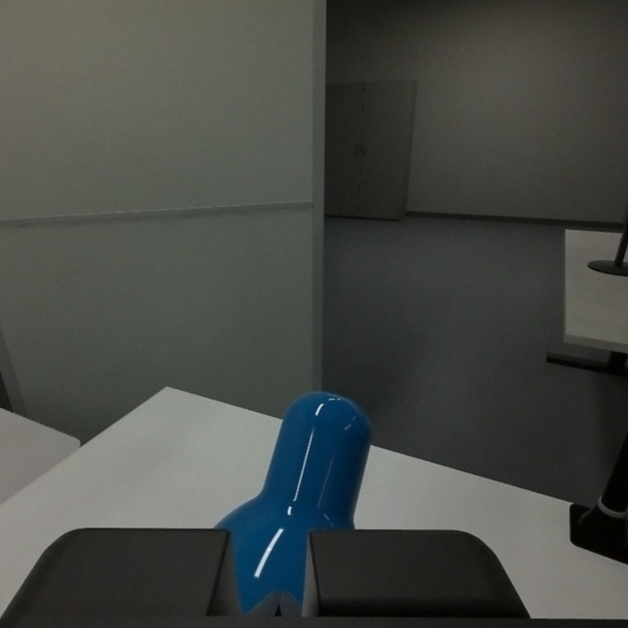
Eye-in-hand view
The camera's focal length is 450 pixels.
the spot at pixel column 271, row 541 horizontal offset from tool tip: Left: 0.5 cm
forward distance from the gripper tips along the gripper's axis to the spot at pixel column 297, row 469: 8.8 cm
end effector approach distance the spot at pixel column 271, row 541: 5.8 cm
